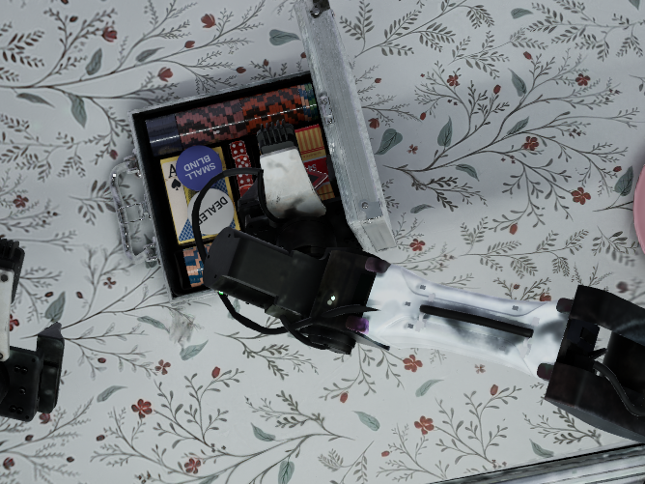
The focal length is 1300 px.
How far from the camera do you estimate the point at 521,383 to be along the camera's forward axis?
1334 millimetres

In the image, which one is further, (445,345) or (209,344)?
(209,344)

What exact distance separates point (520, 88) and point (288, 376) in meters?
0.394

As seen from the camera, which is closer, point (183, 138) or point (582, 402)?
point (582, 402)

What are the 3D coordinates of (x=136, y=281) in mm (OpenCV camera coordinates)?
(-192, 41, 1344)

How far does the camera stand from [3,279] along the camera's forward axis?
1.037 meters

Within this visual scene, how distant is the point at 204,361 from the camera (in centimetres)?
133.1

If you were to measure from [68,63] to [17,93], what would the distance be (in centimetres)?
6.2

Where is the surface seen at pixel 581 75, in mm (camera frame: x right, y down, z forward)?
(278, -178, 1392)

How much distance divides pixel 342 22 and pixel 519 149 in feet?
0.767

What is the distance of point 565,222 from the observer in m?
1.364

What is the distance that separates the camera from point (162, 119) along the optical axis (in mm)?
1332

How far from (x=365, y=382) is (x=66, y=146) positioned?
39.9 cm

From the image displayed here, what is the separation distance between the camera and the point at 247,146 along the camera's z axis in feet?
4.434

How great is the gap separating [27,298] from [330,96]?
417 millimetres

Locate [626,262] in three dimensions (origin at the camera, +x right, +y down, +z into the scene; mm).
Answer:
(317, 21, 1358)

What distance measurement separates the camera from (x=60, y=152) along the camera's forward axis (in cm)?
136.6

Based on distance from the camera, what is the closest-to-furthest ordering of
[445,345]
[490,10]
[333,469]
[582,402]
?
[582,402], [445,345], [333,469], [490,10]

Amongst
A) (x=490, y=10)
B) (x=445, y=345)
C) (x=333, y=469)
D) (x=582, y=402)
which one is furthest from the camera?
(x=490, y=10)

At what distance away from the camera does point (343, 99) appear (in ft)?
3.711

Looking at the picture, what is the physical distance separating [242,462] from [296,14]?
0.459 meters

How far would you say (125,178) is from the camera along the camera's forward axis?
1.363m
